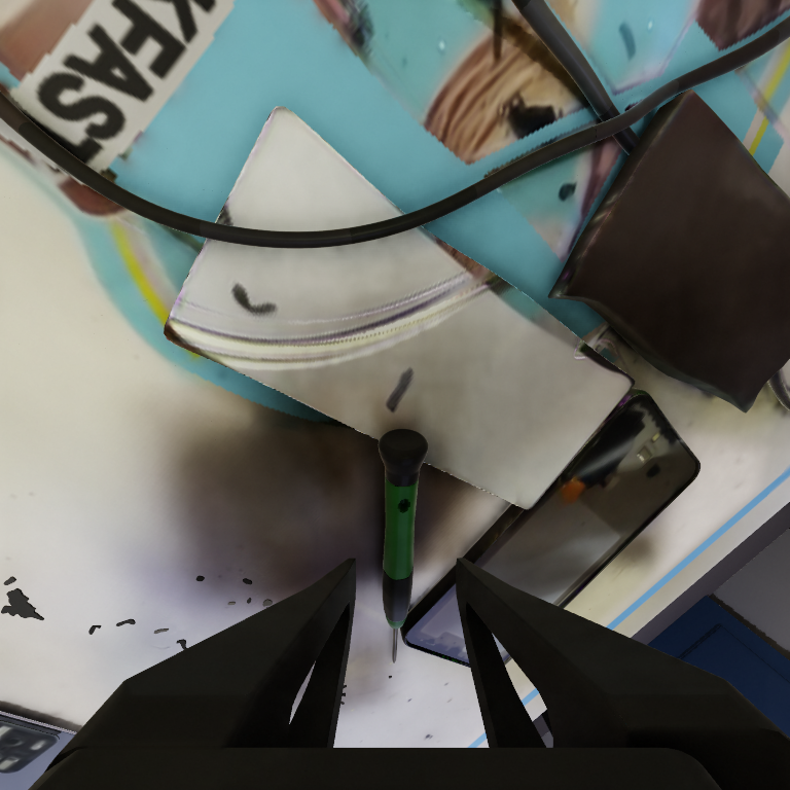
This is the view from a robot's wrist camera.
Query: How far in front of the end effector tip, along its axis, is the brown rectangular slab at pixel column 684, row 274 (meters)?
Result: 0.006 m ahead.
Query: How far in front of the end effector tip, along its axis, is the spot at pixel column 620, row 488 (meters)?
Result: 0.037 m ahead.
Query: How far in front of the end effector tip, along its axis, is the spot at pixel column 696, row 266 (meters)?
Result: 0.006 m ahead.
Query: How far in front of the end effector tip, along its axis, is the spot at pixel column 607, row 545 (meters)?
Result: 0.047 m ahead.
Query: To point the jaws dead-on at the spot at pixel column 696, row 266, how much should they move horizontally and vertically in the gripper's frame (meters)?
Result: The gripper should go 0.108 m to the right and 0.114 m up.
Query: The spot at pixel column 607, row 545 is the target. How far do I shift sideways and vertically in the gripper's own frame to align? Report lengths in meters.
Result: In the end effector's frame, pointing the fingers straight at the spot at pixel column 607, row 545 calls for a shift of 0.110 m to the right and 0.017 m down.
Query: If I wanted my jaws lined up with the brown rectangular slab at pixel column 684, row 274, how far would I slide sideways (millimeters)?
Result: From here, 103 mm to the right.
